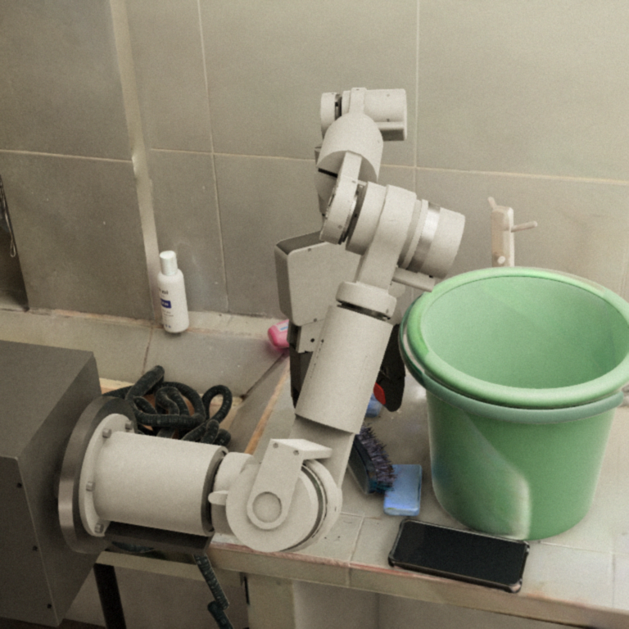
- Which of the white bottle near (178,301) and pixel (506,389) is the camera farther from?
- The white bottle near (178,301).
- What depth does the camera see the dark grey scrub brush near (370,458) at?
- About 5.2 ft.
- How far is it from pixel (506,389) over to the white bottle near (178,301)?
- About 2.6 ft.
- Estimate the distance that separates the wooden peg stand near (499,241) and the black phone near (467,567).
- About 1.6 ft.
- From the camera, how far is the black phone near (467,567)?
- About 4.7 ft.
